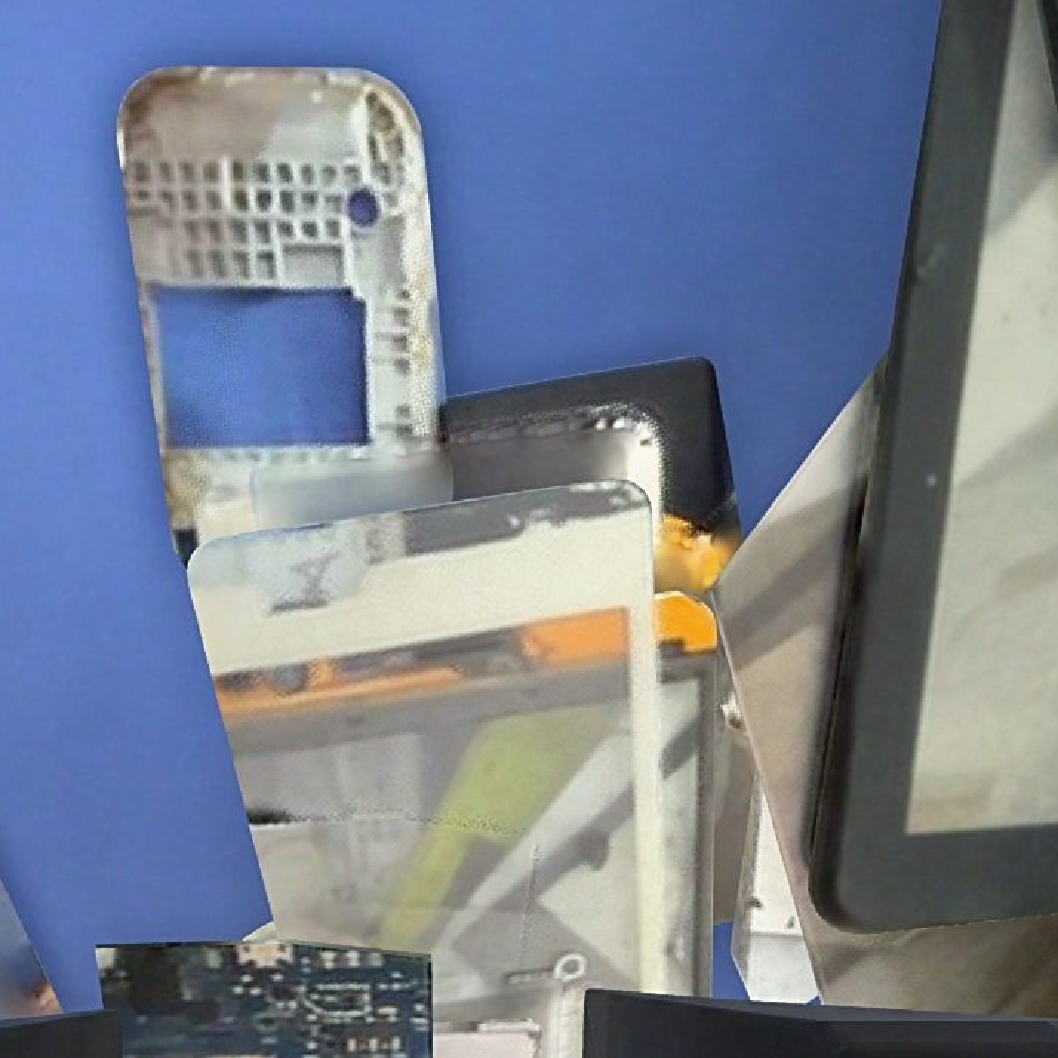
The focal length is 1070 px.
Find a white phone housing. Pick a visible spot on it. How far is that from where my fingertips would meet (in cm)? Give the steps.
Where the fingertips would meet: pixel (352, 1048), depth ≈ 14.4 cm
White phone housing: pixel (243, 353), depth ≈ 15.7 cm
Ahead = object depth − fingertip depth = 15.7 − 14.4 = 1.3 cm
Right of the fingertips ≈ -1.7 cm
Down from the fingertips ≈ -9.7 cm
Total distance = √(ahead² + right² + down²) = √(1.3² + (-1.7)² + (-9.7)²) = 9.9 cm
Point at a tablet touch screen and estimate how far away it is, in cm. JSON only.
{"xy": [986, 737], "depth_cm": 16.5}
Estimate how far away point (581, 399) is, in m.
0.171
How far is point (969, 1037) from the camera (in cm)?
6.8
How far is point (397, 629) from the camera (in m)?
0.140
